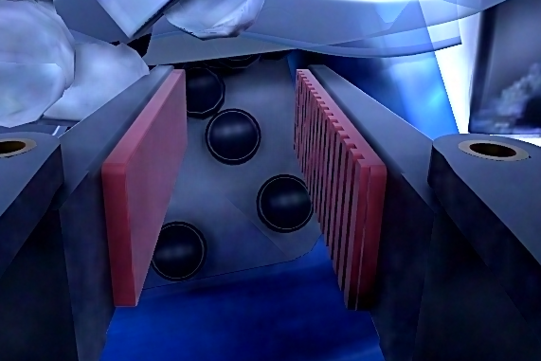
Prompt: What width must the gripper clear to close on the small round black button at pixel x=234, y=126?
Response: 16 millimeters

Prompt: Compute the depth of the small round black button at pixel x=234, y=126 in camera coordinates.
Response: 138 millimeters

